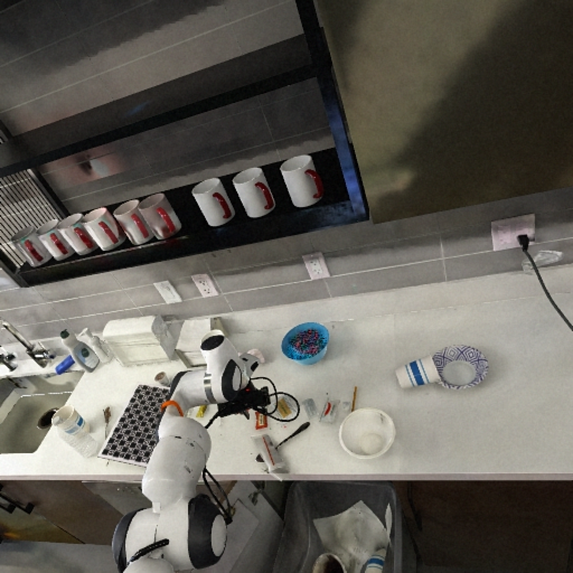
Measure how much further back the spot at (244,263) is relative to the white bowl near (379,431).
Close to 0.30 m.

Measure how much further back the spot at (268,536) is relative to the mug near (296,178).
Close to 0.54 m.

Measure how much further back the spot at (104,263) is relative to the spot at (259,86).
Close to 0.38 m.

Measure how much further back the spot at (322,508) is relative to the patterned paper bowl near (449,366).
Close to 0.29 m.

